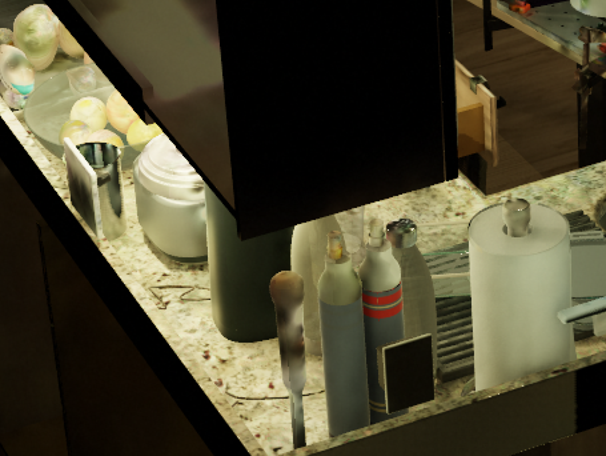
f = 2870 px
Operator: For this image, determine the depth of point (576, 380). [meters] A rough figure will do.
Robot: roughly 4.1 m
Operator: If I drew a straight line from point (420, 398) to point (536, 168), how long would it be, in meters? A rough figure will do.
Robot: roughly 2.6 m
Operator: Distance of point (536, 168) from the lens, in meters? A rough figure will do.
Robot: roughly 6.5 m
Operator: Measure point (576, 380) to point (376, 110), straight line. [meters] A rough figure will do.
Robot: roughly 0.6 m
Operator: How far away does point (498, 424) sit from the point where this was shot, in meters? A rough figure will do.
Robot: roughly 4.0 m
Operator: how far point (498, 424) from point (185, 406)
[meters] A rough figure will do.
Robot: roughly 0.5 m
